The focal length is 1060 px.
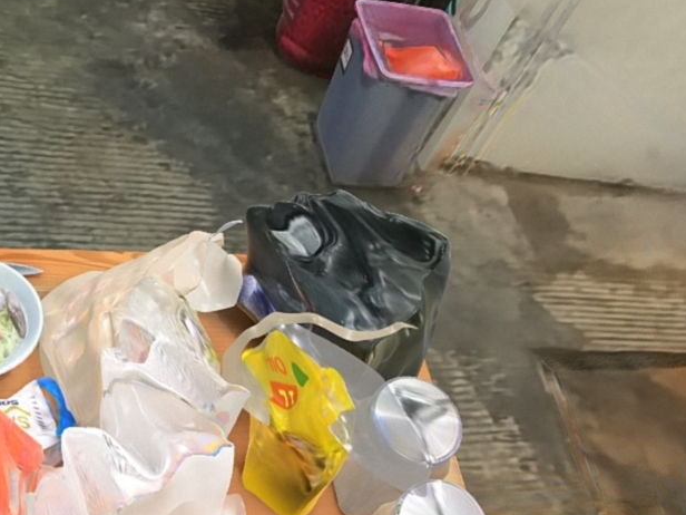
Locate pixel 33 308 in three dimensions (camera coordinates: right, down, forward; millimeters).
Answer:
(-344, 56, 1196)

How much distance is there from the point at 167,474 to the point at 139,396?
80mm

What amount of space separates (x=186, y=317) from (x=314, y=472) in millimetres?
219

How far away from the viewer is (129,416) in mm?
1038

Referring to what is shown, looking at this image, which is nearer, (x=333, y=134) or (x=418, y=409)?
(x=418, y=409)

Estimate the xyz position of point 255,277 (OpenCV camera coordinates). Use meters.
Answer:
(-0.103, 0.023, 1.259)

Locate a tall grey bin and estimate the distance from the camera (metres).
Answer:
(379, 152), 2.545 metres

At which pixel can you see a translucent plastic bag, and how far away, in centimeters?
(145, 324), 106.9 centimeters

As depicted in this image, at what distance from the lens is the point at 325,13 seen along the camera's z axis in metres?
2.691

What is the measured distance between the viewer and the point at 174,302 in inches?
42.92

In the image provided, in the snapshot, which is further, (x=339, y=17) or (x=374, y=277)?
(x=339, y=17)

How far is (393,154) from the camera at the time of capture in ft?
8.422

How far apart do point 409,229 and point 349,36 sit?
133.7 centimetres

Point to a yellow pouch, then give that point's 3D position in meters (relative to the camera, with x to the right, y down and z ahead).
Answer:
[286,446], at (-0.060, 0.200, 1.136)

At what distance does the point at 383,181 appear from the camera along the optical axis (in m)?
2.656

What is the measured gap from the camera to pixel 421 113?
2.456 m

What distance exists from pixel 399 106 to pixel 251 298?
1.241 meters

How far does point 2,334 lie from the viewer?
3.850 ft

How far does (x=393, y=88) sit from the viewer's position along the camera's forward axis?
7.764 ft

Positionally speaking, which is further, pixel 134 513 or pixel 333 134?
pixel 333 134
